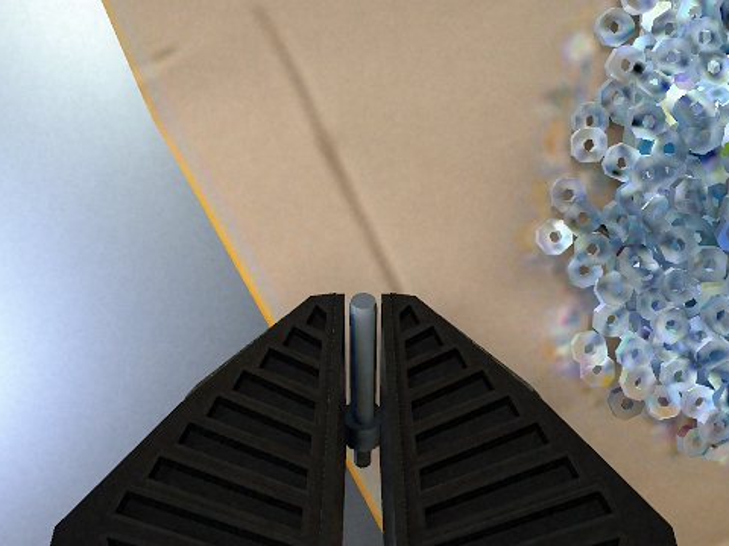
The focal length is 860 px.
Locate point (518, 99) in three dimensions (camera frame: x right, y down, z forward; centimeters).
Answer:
(2.7, -3.1, 15.2)

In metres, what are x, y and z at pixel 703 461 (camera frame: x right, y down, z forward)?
(0.065, 0.036, 0.166)

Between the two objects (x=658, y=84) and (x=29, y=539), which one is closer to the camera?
(x=658, y=84)

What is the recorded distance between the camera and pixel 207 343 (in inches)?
6.65

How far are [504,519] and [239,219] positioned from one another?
3.55 inches

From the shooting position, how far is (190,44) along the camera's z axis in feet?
0.491

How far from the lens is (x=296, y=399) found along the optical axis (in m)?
0.094

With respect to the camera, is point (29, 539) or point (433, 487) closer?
point (433, 487)

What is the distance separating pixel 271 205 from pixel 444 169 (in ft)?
0.105

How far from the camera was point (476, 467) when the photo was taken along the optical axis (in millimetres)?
87

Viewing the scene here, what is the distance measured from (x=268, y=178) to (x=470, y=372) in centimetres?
7.1

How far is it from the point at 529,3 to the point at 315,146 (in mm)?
45

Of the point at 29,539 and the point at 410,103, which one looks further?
the point at 29,539

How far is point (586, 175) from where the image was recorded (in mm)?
155

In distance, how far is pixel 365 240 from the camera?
15.7 centimetres

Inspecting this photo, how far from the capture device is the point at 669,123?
0.479 ft

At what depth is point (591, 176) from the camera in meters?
0.155
